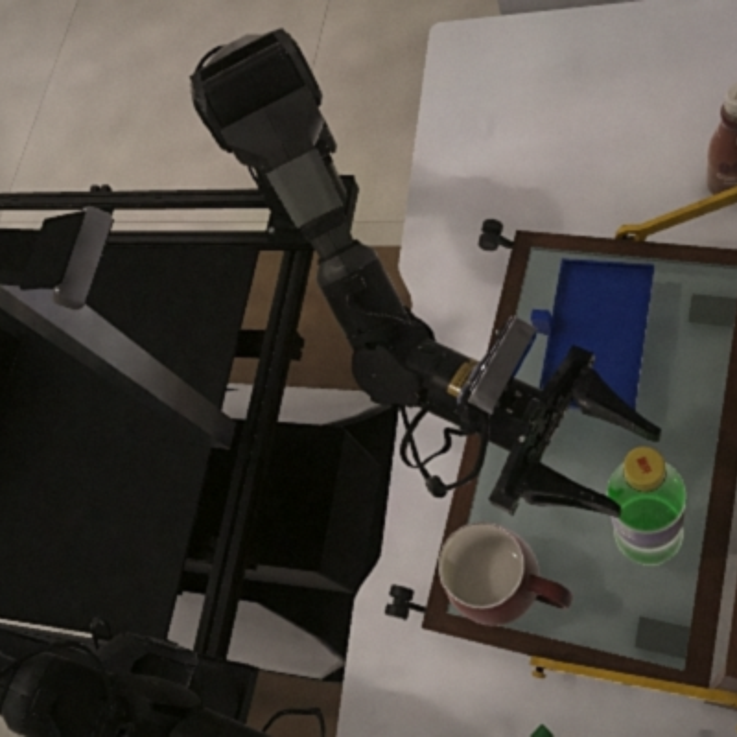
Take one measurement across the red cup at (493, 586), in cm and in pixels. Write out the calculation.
Actual size ≈ 8.7 cm
Edges: (463, 615), (532, 551)
Size in pixels = sqrt((532 - 463)^2 + (615 - 551)^2) = 94 px
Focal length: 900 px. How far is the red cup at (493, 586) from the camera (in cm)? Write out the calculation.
Distance = focal length * actual size / size in pixels = 900 * 8.7 / 94 = 83.3 cm
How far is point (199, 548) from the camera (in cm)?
111.5
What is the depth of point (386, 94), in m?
2.17
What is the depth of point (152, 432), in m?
1.15
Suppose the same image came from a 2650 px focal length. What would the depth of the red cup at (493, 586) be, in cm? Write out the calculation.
Distance = focal length * actual size / size in pixels = 2650 * 8.7 / 94 = 245.3 cm
